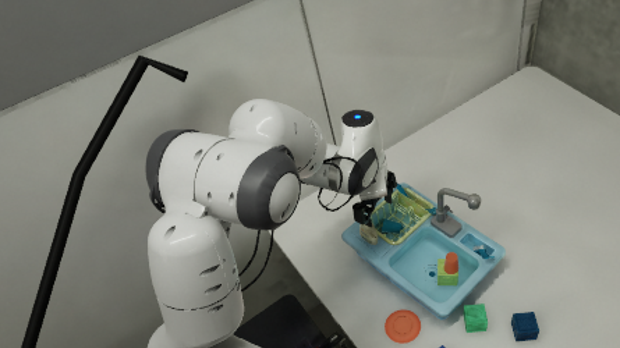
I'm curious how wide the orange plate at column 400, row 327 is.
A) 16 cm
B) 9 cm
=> B)
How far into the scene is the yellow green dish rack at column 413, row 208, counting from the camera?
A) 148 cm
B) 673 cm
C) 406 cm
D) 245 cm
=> A)
